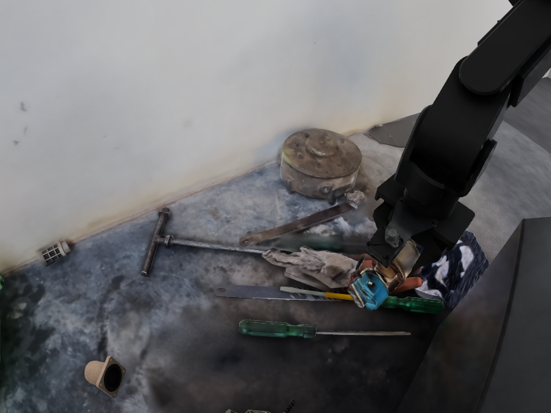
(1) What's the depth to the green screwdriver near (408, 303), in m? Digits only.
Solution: 0.473
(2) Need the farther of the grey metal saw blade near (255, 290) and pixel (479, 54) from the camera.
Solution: grey metal saw blade near (255, 290)
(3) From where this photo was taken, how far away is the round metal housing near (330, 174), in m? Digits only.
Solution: 0.606
